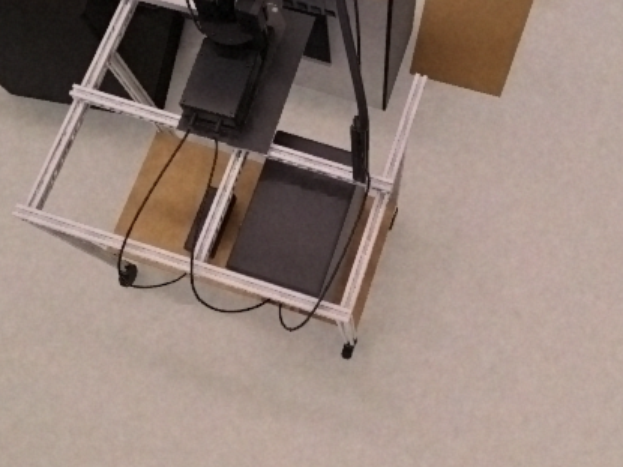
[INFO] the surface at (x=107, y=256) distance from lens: 4.8 ft.
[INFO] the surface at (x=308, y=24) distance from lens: 3.7 ft.
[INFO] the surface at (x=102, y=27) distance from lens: 4.3 ft.
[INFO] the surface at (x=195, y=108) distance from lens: 3.4 ft.
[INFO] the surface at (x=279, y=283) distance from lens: 3.7 ft.
